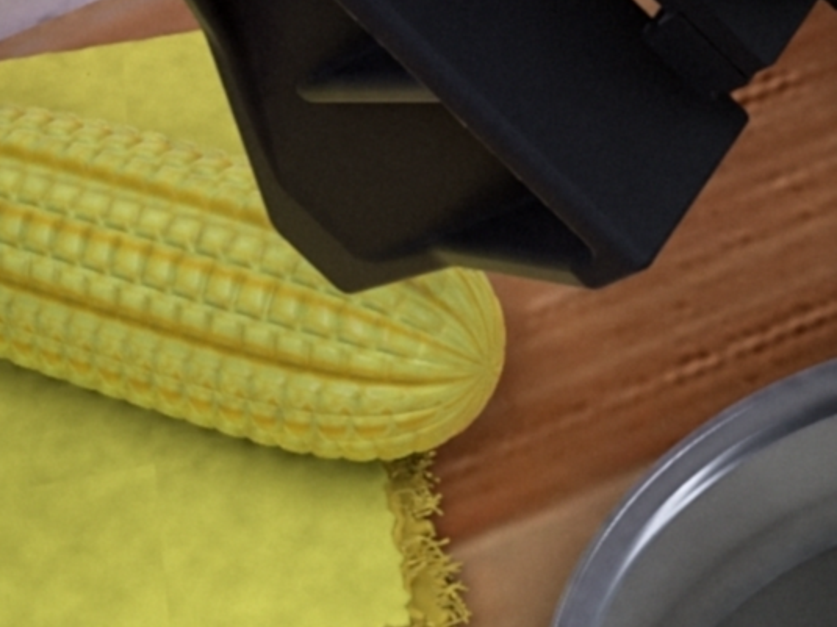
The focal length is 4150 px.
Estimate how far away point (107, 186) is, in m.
0.511
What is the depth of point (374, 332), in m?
0.490
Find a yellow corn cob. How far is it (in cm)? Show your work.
Location: (243, 329)
Opposite edges: (119, 398), (203, 147)
Size in the image = sqrt((203 - 119)^2 + (398 - 147)^2) = 265 px
Real size ≈ 3.3 cm
Depth = focal length * real size / size in the image = 4150 * 3.3 / 265 = 51.7 cm
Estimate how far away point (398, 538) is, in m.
0.507
